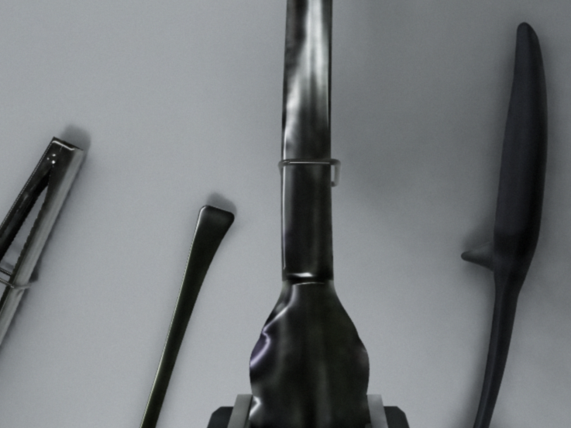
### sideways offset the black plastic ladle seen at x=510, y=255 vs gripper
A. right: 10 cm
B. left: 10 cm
A

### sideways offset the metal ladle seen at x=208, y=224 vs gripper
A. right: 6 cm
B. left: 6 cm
B

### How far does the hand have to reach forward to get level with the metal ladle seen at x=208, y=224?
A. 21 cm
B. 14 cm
B

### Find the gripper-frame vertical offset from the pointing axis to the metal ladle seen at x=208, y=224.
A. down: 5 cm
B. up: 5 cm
B

